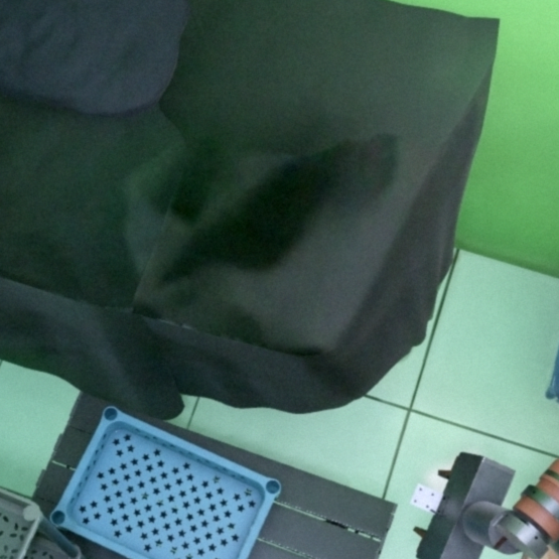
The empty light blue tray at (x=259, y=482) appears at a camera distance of 1.56 m.
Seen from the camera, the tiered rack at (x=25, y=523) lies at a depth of 1.10 m.
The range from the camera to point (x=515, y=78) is 1.73 m.
